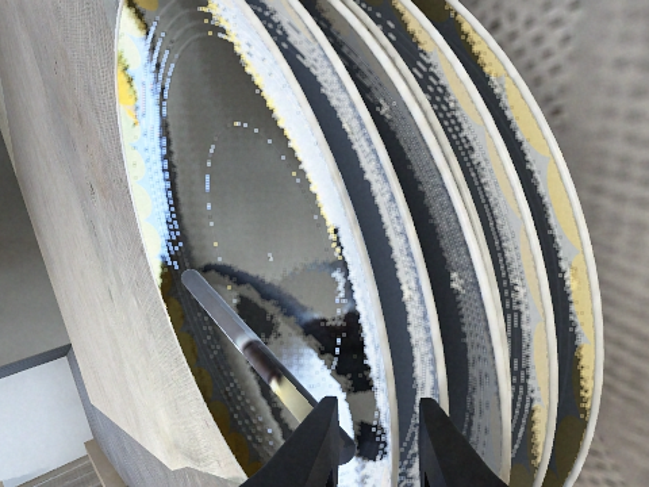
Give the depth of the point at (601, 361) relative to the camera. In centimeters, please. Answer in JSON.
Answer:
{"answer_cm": 10.2}
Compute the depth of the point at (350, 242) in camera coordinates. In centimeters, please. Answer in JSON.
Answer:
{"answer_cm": 12.7}
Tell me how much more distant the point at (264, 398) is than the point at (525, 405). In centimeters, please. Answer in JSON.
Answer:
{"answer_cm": 11.0}
